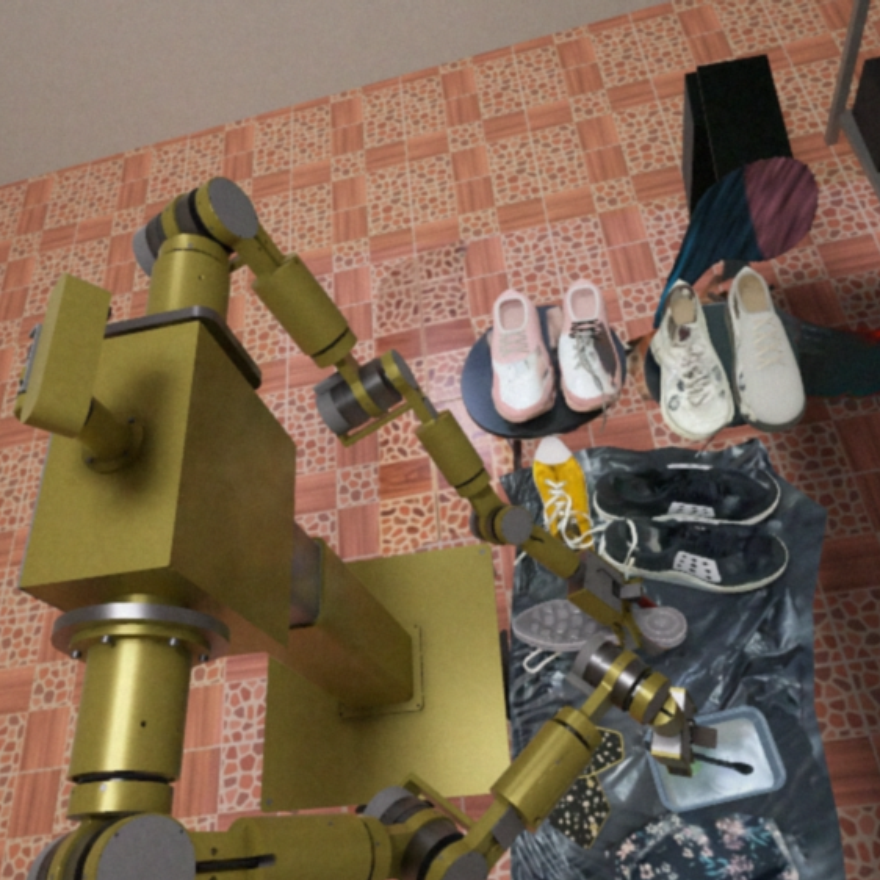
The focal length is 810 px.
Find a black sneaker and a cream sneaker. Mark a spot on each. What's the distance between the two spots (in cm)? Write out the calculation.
Black sneaker: at (764, 558), depth ~ 142.9 cm
Cream sneaker: at (774, 373), depth ~ 150.6 cm
Difference in the image plane ~ 33.5 cm
Depth difference = 150.6 - 142.9 = 7.7 cm
Straight-line distance = sqrt(difference in the image plane**2 + depth difference**2) = sqrt(33.5**2 + 7.7**2) = 34.4 cm
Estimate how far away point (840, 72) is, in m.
2.227
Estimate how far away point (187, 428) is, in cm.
84.5
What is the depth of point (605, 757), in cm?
137.8
